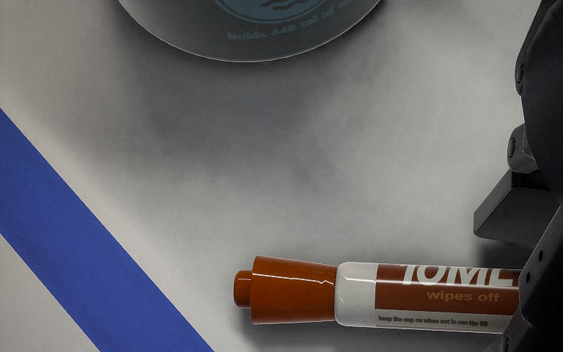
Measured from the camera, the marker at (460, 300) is 48.1 cm away.
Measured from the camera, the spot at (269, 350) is 50.1 cm away.
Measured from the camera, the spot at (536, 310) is 41.5 cm away.
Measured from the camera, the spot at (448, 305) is 48.2 cm away.
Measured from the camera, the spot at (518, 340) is 42.9 cm away.
